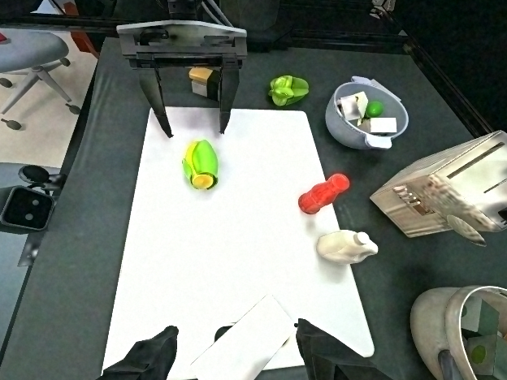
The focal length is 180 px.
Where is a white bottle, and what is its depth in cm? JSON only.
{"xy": [352, 243], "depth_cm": 18.1}
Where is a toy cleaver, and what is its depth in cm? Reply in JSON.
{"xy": [243, 339], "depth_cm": 18.7}
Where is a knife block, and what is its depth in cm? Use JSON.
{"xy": [462, 179], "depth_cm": 17.1}
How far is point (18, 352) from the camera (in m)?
0.174
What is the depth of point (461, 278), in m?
0.243
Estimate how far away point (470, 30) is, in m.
0.374
